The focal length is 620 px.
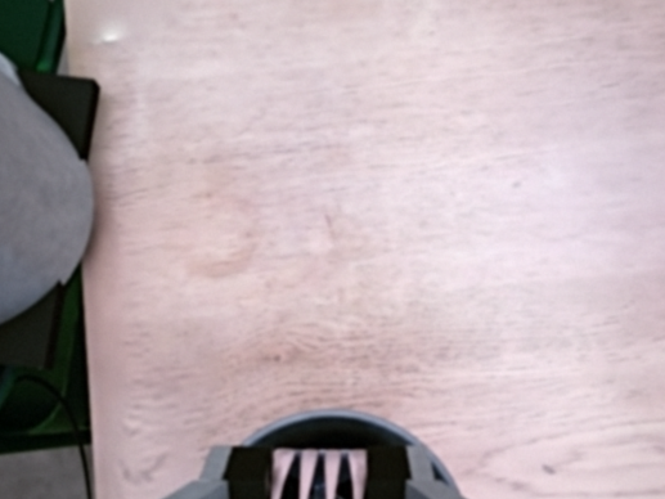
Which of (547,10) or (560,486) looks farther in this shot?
(547,10)

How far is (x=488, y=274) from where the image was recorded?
1.180 feet

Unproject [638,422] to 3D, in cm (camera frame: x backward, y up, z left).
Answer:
(-33.4, -9.8, -17.3)

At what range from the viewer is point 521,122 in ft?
1.259

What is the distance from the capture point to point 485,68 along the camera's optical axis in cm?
39.3

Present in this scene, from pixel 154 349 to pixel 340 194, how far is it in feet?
0.462

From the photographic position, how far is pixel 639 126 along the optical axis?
1.250 feet

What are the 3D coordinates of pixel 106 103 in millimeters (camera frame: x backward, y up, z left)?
(-394, 85, 136)

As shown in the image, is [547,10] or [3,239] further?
[547,10]

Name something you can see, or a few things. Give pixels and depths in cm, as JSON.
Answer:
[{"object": "fork", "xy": [314, 473], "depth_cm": 17.6}]

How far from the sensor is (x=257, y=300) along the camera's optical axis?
1.179 feet

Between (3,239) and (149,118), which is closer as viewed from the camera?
(3,239)

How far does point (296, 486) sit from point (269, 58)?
25.6 centimetres

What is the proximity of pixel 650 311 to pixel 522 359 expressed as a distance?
3.12 inches

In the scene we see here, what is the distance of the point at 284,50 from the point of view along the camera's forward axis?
1.313ft

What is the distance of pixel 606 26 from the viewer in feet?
1.308

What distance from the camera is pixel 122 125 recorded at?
39.0cm

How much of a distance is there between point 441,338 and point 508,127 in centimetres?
13.4
